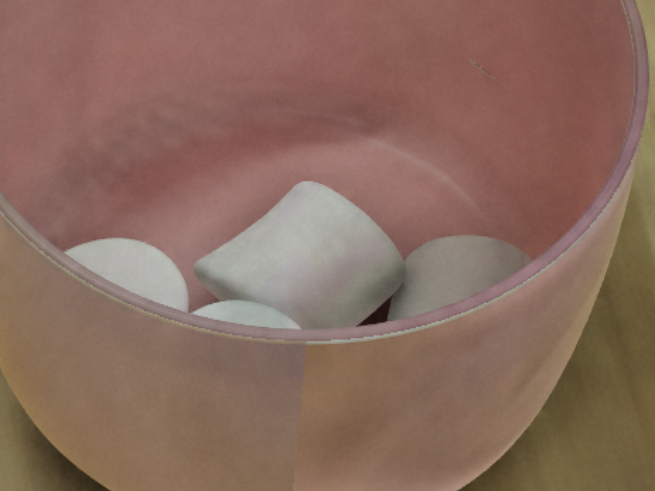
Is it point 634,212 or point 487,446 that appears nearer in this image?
point 487,446

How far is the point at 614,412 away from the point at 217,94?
0.345ft

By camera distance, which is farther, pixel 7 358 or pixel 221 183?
pixel 221 183

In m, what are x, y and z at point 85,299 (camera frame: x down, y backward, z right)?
(0.009, -0.568, -0.041)

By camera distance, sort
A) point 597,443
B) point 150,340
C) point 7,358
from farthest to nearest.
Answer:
point 597,443 > point 7,358 > point 150,340

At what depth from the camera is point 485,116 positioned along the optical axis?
0.67m

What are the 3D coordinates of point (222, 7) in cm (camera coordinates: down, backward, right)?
(-4.8, -67.4, -2.1)

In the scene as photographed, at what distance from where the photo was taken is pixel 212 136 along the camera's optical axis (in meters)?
0.69

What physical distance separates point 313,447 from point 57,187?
111 millimetres

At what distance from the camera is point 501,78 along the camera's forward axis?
66.4 centimetres

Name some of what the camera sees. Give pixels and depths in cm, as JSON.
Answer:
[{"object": "marshmallow", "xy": [311, 263], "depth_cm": 63.1}]

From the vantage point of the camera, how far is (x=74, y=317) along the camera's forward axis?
574 mm

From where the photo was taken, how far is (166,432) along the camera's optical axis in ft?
1.93

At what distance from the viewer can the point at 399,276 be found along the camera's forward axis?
25.31 inches

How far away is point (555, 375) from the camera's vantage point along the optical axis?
0.62 metres

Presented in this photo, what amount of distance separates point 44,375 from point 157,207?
0.08m

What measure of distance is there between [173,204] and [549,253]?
0.12 meters

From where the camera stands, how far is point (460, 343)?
1.874 ft
